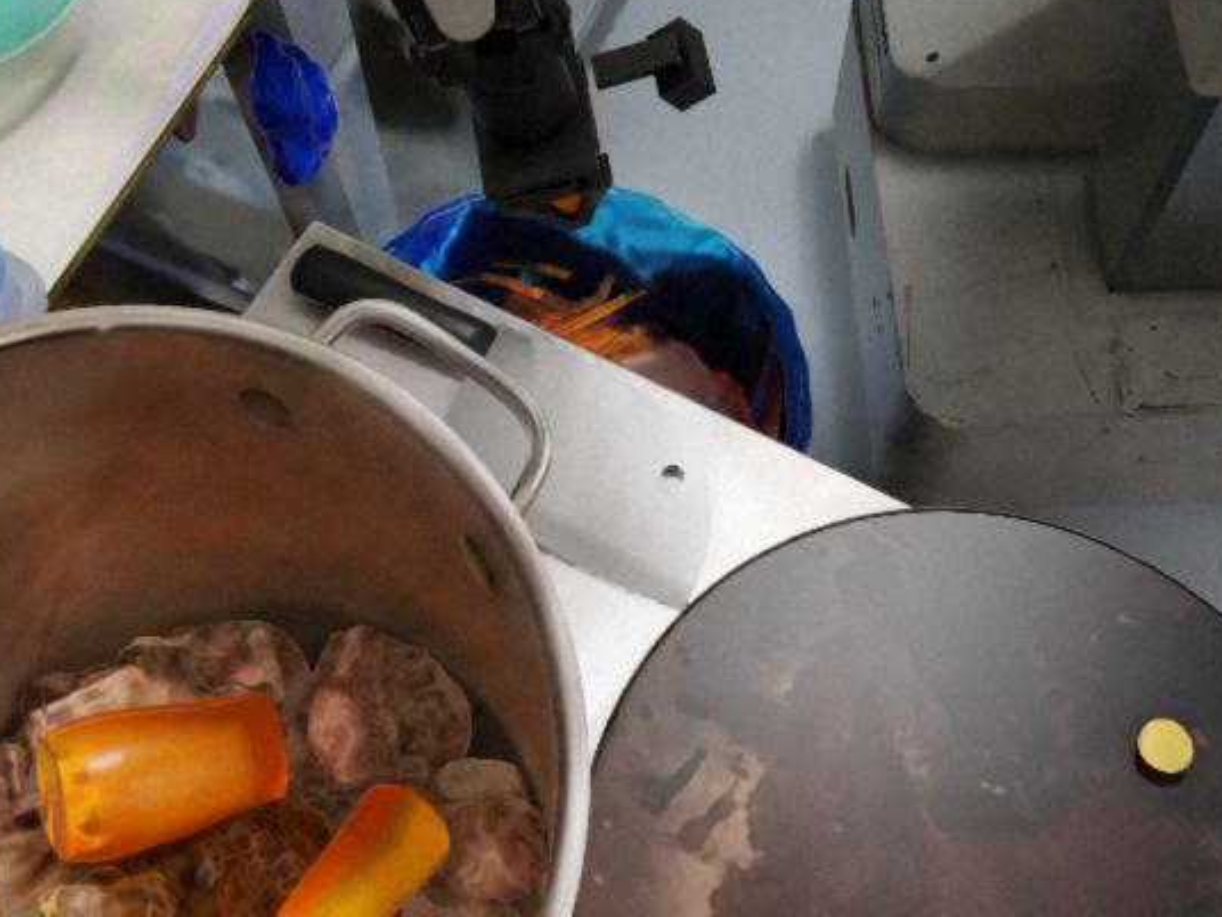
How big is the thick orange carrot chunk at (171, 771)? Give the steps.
Real size ≈ 10.2 cm
Edges: (39, 798), (286, 749)
Size in pixels = √((286 - 39)² + (798 - 749)²) = 252 px
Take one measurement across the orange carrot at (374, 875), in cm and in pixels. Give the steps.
Real size ≈ 4.0 cm
Edges: (330, 842), (407, 900)
Size in pixels = √((407 - 330)² + (900 - 842)²) = 96 px
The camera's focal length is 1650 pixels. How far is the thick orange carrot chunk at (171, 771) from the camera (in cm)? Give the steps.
Distance from the camera = focal length · real size / size in pixels = 1650 · 10.2 / 252 = 66.8 cm
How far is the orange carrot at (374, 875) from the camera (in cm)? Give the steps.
Distance from the camera = focal length · real size / size in pixels = 1650 · 4.0 / 96 = 68.8 cm
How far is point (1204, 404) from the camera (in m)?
1.38
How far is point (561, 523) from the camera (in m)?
0.84
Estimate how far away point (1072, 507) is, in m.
1.53
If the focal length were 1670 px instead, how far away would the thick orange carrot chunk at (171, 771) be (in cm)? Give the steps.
Distance from the camera = focal length · real size / size in pixels = 1670 · 10.2 / 252 = 67.6 cm
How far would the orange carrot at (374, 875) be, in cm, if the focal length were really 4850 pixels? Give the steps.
Distance from the camera = focal length · real size / size in pixels = 4850 · 4.0 / 96 = 202.1 cm
